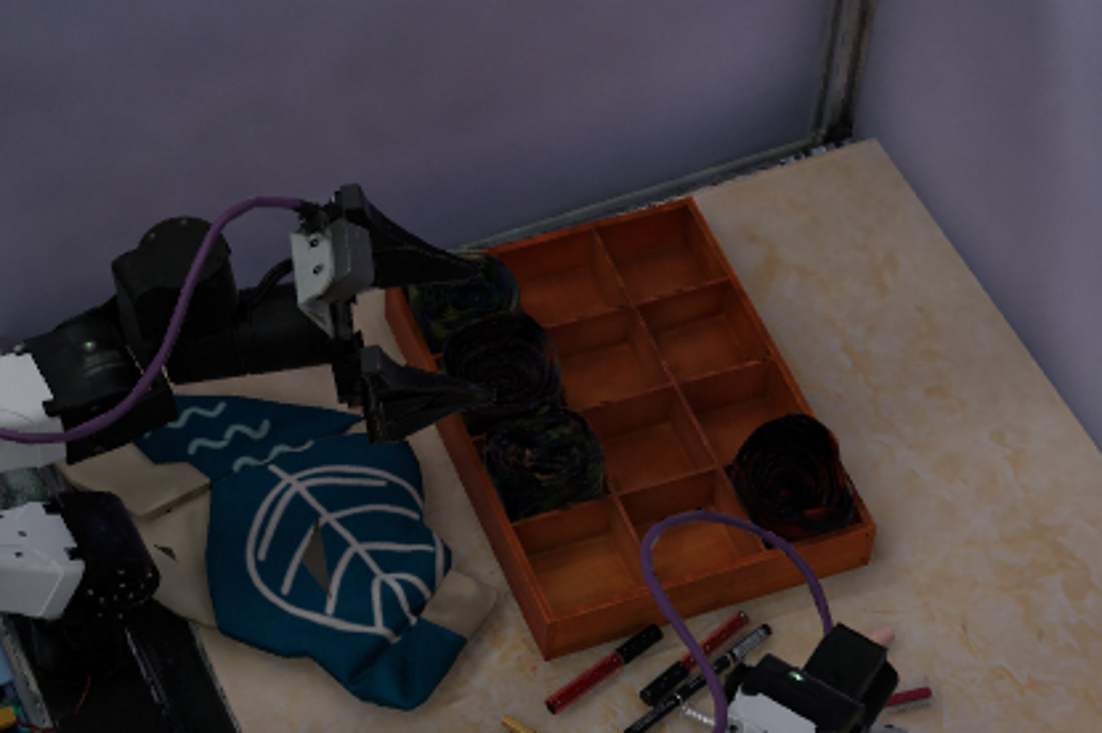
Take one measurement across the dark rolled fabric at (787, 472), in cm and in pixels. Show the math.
Physical span: about 9.7 cm
Opposite edges: (771, 420), (808, 538)
Span in the image = sqrt((808 - 771)^2 + (538 - 420)^2) = 124 px
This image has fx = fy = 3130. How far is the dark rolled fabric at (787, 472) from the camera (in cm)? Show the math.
Distance from the camera = focal length * physical span / span in the image = 3130 * 9.7 / 124 = 244.8 cm
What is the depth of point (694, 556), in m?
2.343
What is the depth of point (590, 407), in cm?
237.1
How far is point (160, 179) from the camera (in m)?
2.389
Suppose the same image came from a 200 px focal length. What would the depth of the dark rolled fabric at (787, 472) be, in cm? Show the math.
Distance from the camera = focal length * physical span / span in the image = 200 * 9.7 / 124 = 15.6 cm
